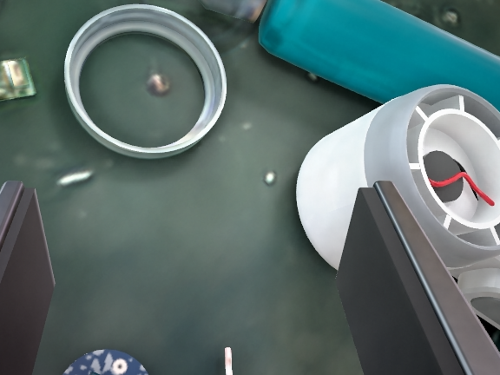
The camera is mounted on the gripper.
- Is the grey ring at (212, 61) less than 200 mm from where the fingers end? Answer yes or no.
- Yes
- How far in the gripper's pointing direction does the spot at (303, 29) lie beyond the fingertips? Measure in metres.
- 0.10 m
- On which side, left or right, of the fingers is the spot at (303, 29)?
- Right
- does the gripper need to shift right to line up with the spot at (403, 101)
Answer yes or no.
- Yes
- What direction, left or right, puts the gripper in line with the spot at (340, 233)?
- Right
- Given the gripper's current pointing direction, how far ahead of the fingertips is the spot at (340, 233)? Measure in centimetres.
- 4 cm
